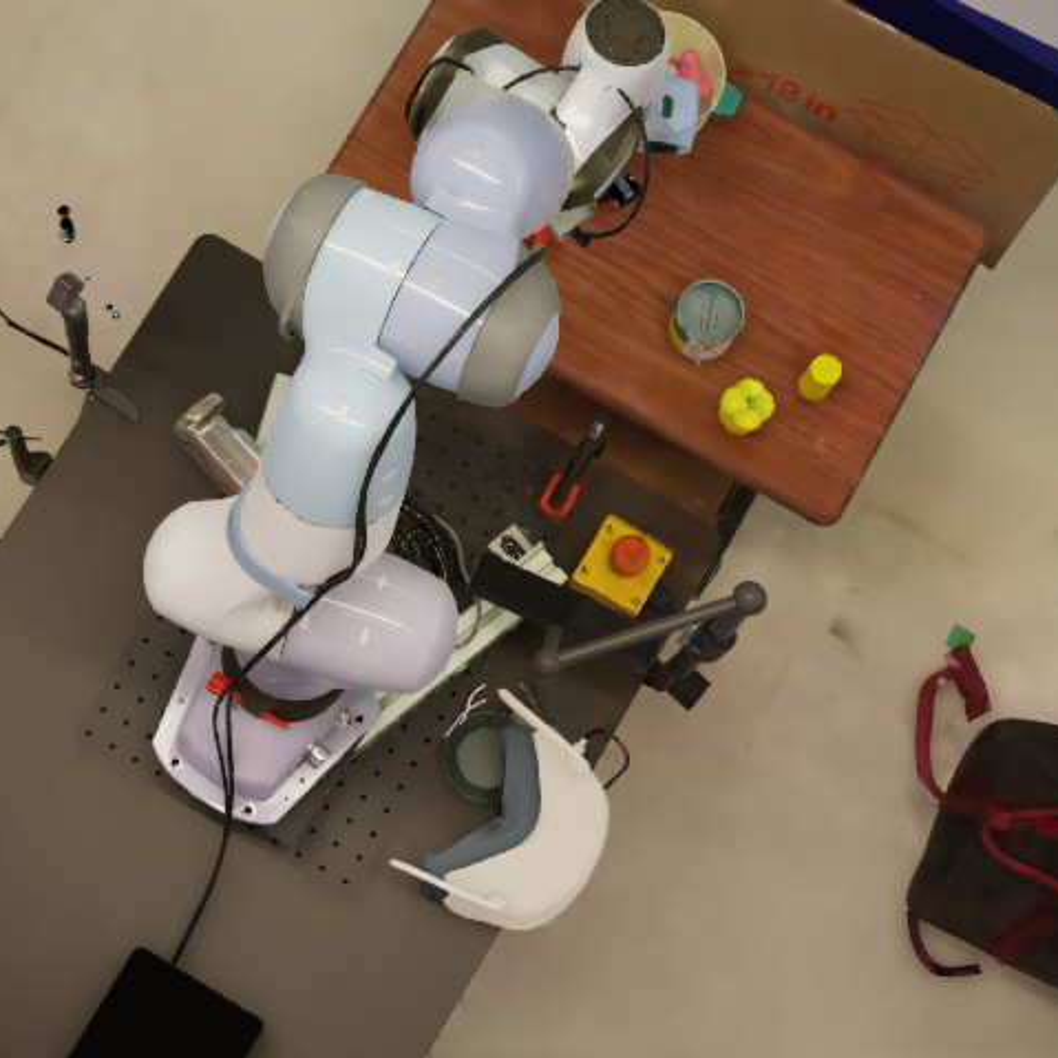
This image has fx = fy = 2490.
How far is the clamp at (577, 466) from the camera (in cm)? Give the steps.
True size ≈ 10.7 cm
Edges: (550, 514), (605, 417)
Size in pixels = √((605 - 550)² + (514 - 417)²) = 112 px
Depth = focal length × true size / size in pixels = 2490 × 10.7 / 112 = 237.9 cm
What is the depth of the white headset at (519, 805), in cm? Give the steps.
True size ≈ 19.5 cm
Edges: (464, 916), (556, 731)
Size in pixels = √((556 - 464)² + (916 - 731)²) = 207 px
Depth = focal length × true size / size in pixels = 2490 × 19.5 / 207 = 234.6 cm
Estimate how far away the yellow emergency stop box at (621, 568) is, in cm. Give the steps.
True size ≈ 9.7 cm
Edges: (587, 549), (673, 598)
Size in pixels = √((673 - 587)² + (598 - 549)²) = 99 px
Depth = focal length × true size / size in pixels = 2490 × 9.7 / 99 = 244.0 cm
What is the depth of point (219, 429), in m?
2.340
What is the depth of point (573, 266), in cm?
243.9
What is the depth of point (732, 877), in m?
3.084
